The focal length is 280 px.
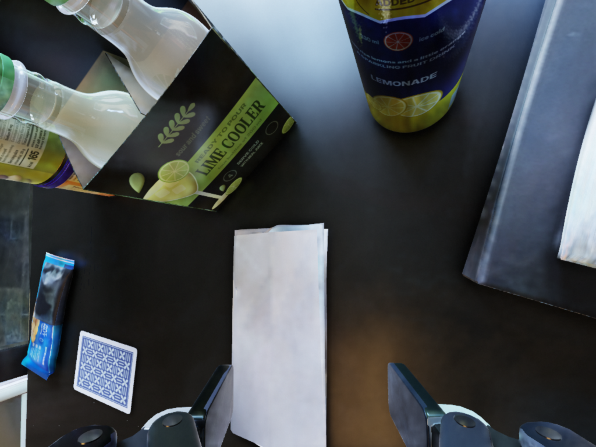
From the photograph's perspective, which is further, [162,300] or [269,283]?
[162,300]

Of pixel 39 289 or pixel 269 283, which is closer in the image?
pixel 269 283

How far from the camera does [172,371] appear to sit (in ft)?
0.845

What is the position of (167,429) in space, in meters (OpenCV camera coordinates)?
(-0.034, 0.054, 0.073)

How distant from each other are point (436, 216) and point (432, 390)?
11.3 cm

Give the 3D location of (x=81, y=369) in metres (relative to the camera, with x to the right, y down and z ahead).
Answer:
(-0.233, 0.158, 0.300)

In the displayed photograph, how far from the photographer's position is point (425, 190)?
0.623ft

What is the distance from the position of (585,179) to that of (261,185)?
0.642ft

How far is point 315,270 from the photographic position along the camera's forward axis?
20.6 cm

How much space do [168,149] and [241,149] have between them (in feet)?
0.184

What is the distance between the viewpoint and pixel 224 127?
17.7cm

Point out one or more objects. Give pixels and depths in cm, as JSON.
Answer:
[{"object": "blue playing card", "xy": [114, 367], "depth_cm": 28.3}, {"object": "snack packet", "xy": [52, 312], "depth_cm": 30.9}, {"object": "white paper napkin", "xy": [290, 258], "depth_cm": 21.1}]

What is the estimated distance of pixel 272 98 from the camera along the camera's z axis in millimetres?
189

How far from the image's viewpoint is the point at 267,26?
0.811ft

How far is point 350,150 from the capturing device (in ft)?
0.693

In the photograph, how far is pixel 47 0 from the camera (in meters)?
0.103

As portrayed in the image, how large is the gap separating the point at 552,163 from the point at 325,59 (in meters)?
0.170

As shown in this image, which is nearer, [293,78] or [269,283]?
[269,283]
